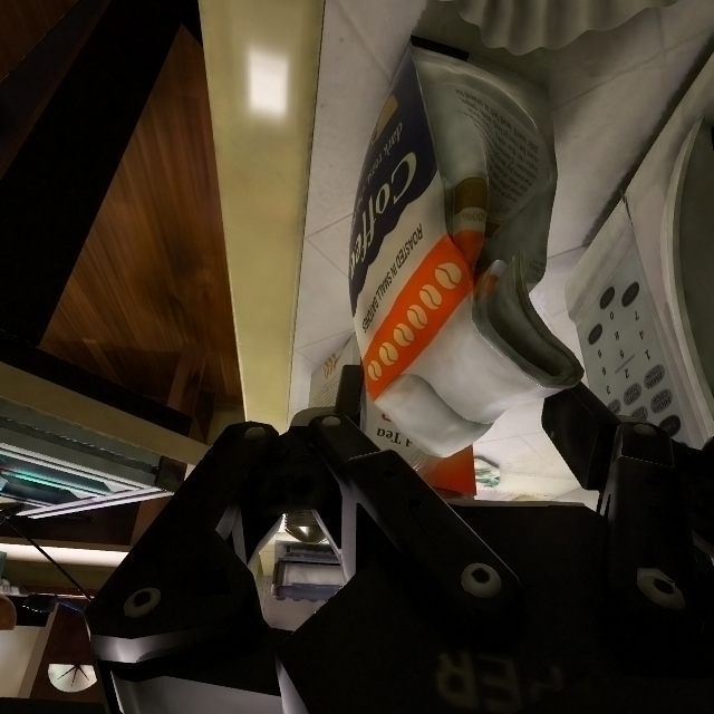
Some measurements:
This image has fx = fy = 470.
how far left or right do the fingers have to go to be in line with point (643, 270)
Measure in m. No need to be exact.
Just about 0.11 m to the right.
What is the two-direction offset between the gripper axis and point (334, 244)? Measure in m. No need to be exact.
You'd move 0.05 m to the left and 0.02 m up.
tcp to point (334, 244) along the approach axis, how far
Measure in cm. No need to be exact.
Estimated 18 cm.
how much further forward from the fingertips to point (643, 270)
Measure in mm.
Estimated 83 mm.
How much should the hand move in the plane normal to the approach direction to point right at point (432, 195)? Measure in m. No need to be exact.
To line the gripper up with point (432, 195) in its own frame, it should move 0.01 m to the left and 0.06 m up.
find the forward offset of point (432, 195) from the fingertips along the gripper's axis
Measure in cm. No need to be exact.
2 cm in the pointing direction.
